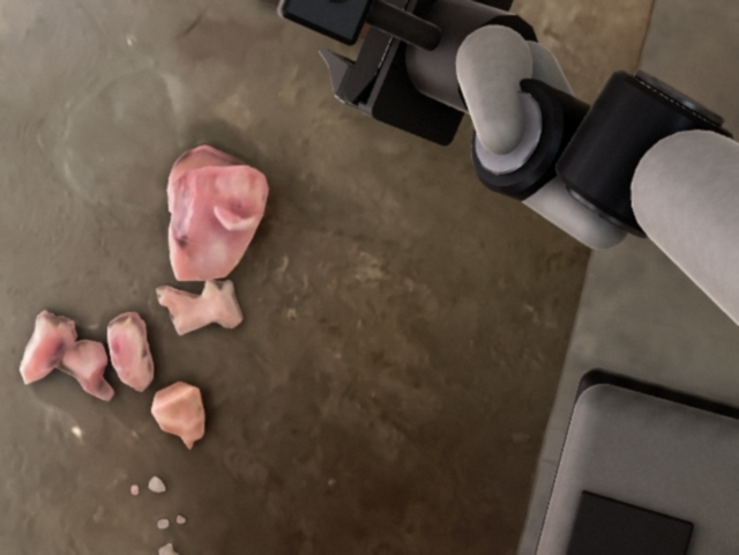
Prompt: Which one is more distant from the lens: point <383, 104> or the oval meat chunk @ <124, 341>?
(1) the oval meat chunk @ <124, 341>
(2) point <383, 104>
Response: (1) the oval meat chunk @ <124, 341>

Prompt: Say the depth of the peach-orange meat chunk @ <183, 420>.
(1) 63.0 cm
(2) 89.0 cm
(3) 31.6 cm
(4) 44.6 cm
Response: (2) 89.0 cm

Prompt: What's the range from the camera to point <196, 189>?
(1) 84.7 cm
(2) 320.2 cm
(3) 164.6 cm
Response: (1) 84.7 cm

Prompt: Depth to point <484, 84>, please.
(1) 37.4 cm
(2) 24.0 cm
(3) 58.2 cm
(4) 90.5 cm
Response: (3) 58.2 cm

Prompt: Which object has the greater depth, point <706, 471> or the pale pink meat scrap @ <224, 309>?
(1) the pale pink meat scrap @ <224, 309>
(2) point <706, 471>
Response: (2) point <706, 471>

Prompt: I want to know how far point <340, 32> is from the camera.
(1) 176.8 cm
(2) 60.0 cm
(3) 103.0 cm
Response: (2) 60.0 cm

Prompt: distance from point <383, 104> to the peach-orange meat chunk @ <183, 420>?
(1) 65.3 cm
(2) 123.9 cm
(3) 34.4 cm
Response: (3) 34.4 cm

